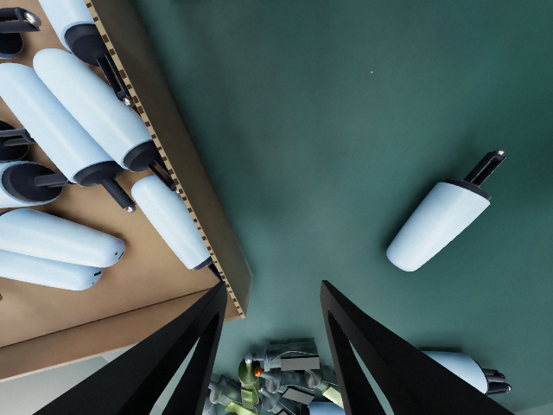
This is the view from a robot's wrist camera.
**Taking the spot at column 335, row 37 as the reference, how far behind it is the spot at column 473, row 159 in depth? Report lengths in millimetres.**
Depth difference is 27 mm.

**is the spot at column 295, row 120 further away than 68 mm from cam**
yes

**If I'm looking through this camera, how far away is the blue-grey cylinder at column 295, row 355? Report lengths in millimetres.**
About 226 mm.

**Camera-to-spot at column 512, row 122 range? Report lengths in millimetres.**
I'd say 165 mm.

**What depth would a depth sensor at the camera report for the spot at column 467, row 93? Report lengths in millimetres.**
Maybe 158 mm.

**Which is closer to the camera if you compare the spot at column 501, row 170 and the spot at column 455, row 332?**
Looks like the spot at column 501, row 170.

